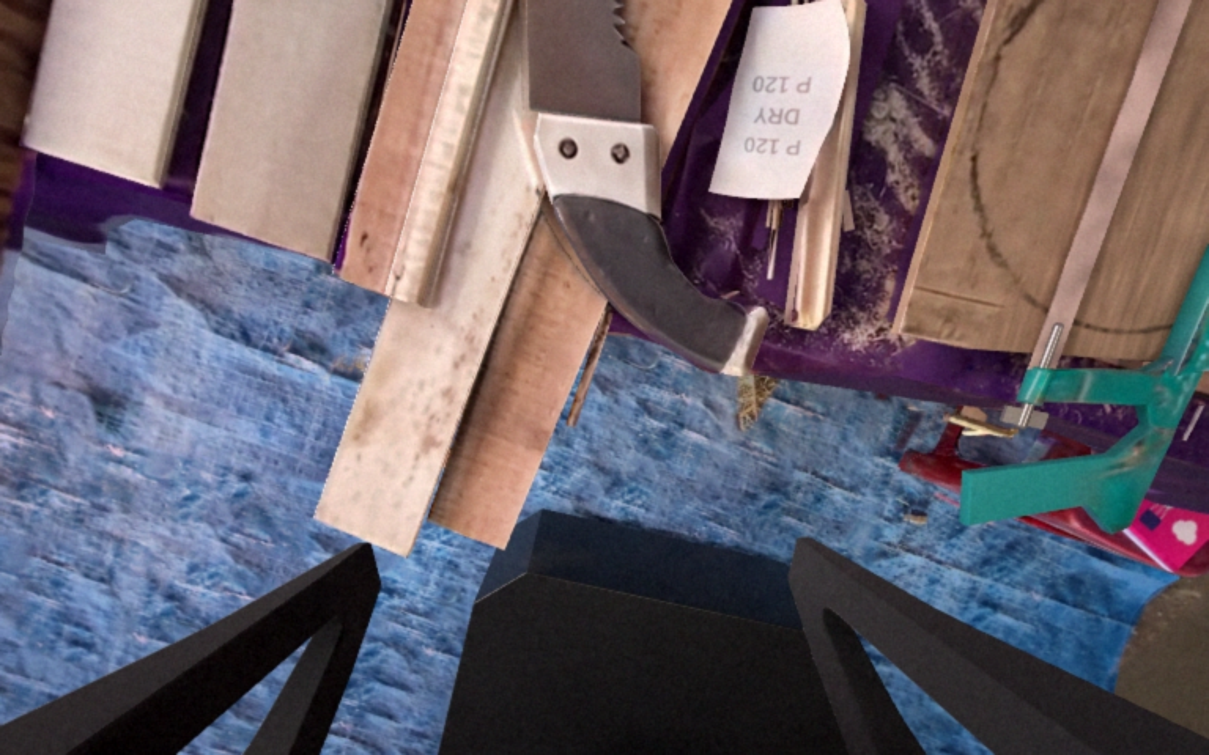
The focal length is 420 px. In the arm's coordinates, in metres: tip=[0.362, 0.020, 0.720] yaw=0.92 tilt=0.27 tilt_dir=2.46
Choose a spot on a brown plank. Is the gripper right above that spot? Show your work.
Brown plank: at (433, 77)
Going straight down, the gripper lands at: (586, 359)
Error right in the image ~ -0.081 m
Error up in the image ~ 0.185 m
Image right, in the arm's axes = (cos(yaw), sin(yaw)) = (cos(0.92), sin(0.92)) = (0.606, 0.796)
Image up, in the arm's axes = (-sin(yaw), cos(yaw)) = (-0.796, 0.606)
Move = error right * image right + error up * image up = -0.081 * (0.606, 0.796) + 0.185 * (-0.796, 0.606) = (-0.196, 0.048) m
Goal = tip + move = (0.362, 0.020) + (-0.196, 0.048) = (0.166, 0.068) m
Distance to move = sqrt((-0.196)**2 + 0.048**2) = 0.202 m
Lined up (within 0.02 m)? 0.202 >= 0.02, so no
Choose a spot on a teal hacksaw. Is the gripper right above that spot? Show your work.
Teal hacksaw: at (1154, 384)
Going straight down, the gripper lands at: (586, 359)
Error right in the image ~ 0.296 m
Error up in the image ~ 0.028 m (measured parallel to the ground, though from here the point appears below the landing spot)
Image right, in the arm's axes = (cos(yaw), sin(yaw)) = (cos(0.92), sin(0.92)) = (0.606, 0.796)
Image up, in the arm's axes = (-sin(yaw), cos(yaw)) = (-0.796, 0.606)
Move = error right * image right + error up * image up = 0.296 * (0.606, 0.796) + 0.028 * (-0.796, 0.606) = (0.157, 0.253) m
Goal = tip + move = (0.362, 0.020) + (0.157, 0.253) = (0.519, 0.273) m
Distance to move = sqrt(0.157**2 + 0.253**2) = 0.298 m
Lined up (within 0.02 m)? 0.298 >= 0.02, so no
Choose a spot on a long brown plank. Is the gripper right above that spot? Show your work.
Long brown plank: at (548, 323)
Going straight down, the gripper lands at: (586, 359)
Error right in the image ~ -0.022 m
Error up in the image ~ 0.059 m
Image right, in the arm's axes = (cos(yaw), sin(yaw)) = (cos(0.92), sin(0.92)) = (0.606, 0.796)
Image up, in the arm's axes = (-sin(yaw), cos(yaw)) = (-0.796, 0.606)
Move = error right * image right + error up * image up = -0.022 * (0.606, 0.796) + 0.059 * (-0.796, 0.606) = (-0.060, 0.018) m
Goal = tip + move = (0.362, 0.020) + (-0.060, 0.018) = (0.302, 0.038) m
Distance to move = sqrt((-0.060)**2 + 0.018**2) = 0.063 m
Lined up (within 0.02 m)? 0.063 >= 0.02, so no
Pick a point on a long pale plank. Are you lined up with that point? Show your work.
Long pale plank: at (383, 486)
Going straight down, the gripper lands at: (586, 359)
Error right in the image ~ -0.115 m
Error up in the image ~ -0.035 m
Image right, in the arm's axes = (cos(yaw), sin(yaw)) = (cos(0.92), sin(0.92)) = (0.606, 0.796)
Image up, in the arm's axes = (-sin(yaw), cos(yaw)) = (-0.796, 0.606)
Move = error right * image right + error up * image up = -0.115 * (0.606, 0.796) + (-0.035) * (-0.796, 0.606) = (-0.042, -0.113) m
Goal = tip + move = (0.362, 0.020) + (-0.042, -0.113) = (0.320, -0.093) m
Distance to move = sqrt((-0.042)**2 + (-0.113)**2) = 0.121 m
Lined up (within 0.02 m)? 0.121 >= 0.02, so no
